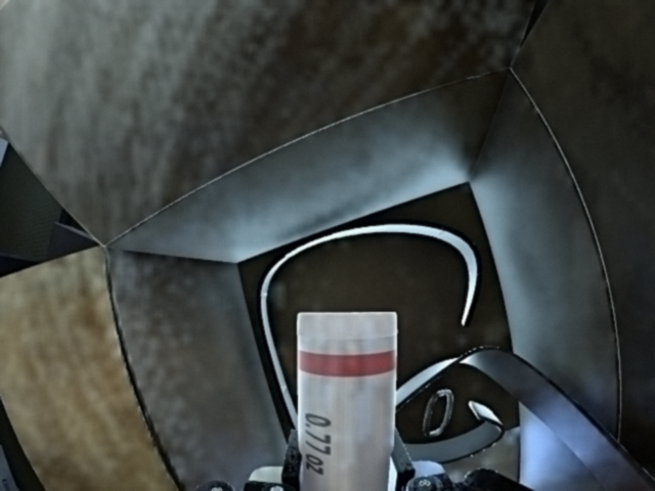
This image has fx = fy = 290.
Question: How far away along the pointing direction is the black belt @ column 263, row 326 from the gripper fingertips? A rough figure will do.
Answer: Close to 9 centimetres.

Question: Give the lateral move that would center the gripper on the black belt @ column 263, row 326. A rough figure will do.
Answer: Maybe 6 centimetres to the left.

